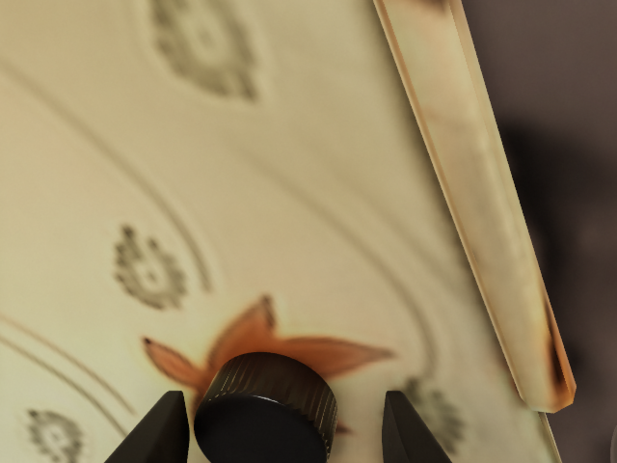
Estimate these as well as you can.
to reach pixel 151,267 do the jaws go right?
no
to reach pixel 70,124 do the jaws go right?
no
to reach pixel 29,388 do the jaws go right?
no
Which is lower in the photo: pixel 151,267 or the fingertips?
In the photo, the fingertips appear lower than pixel 151,267.
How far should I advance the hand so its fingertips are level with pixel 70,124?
It's 1.2 cm.
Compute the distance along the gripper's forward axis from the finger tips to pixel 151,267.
That'd be 1.2 cm.
